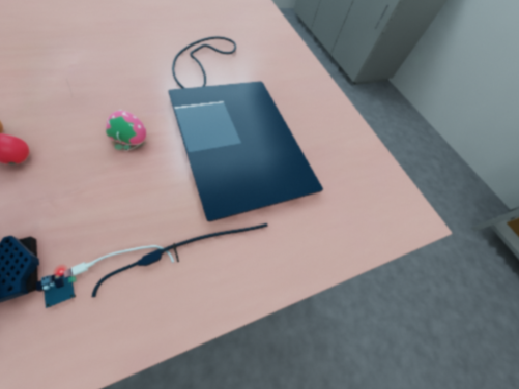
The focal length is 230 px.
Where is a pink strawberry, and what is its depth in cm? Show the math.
Location: (130, 127)
Endpoints: (124, 110), (127, 151)
Size in pixels = √((127 - 124)² + (151 - 110)²) = 41 px
Actual size ≈ 7.5 cm
Depth = focal length × actual size / size in pixels = 230 × 7.5 / 41 = 42.1 cm
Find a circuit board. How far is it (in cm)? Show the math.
Location: (62, 283)
Endpoints: (60, 264), (73, 297)
Size in pixels = √((73 - 60)² + (297 - 264)²) = 35 px
Actual size ≈ 5.2 cm
Depth = focal length × actual size / size in pixels = 230 × 5.2 / 35 = 34.2 cm
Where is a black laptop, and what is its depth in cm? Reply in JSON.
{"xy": [235, 146], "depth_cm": 47.4}
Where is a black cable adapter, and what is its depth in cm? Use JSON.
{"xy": [156, 258], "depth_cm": 35.3}
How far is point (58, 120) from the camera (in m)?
0.460
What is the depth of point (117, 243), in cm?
36.5
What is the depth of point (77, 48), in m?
0.571
